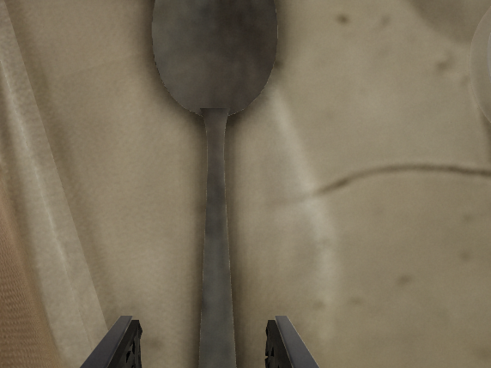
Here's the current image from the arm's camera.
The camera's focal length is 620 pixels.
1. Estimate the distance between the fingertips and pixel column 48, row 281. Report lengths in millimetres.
64 mm
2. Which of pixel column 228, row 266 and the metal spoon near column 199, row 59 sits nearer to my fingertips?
pixel column 228, row 266
